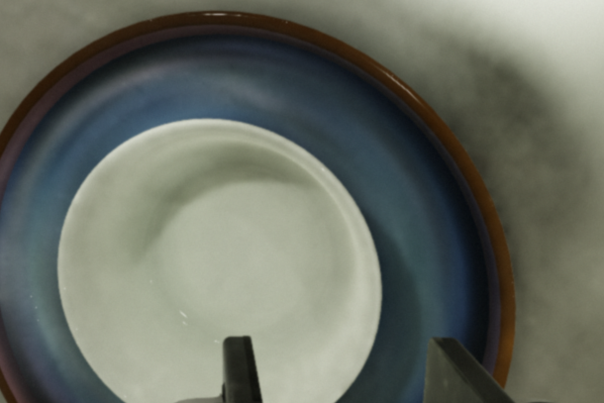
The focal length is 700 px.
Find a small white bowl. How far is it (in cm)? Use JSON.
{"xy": [165, 251], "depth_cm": 29.3}
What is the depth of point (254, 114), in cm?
27.7
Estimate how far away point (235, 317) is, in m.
0.290
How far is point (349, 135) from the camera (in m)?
0.267
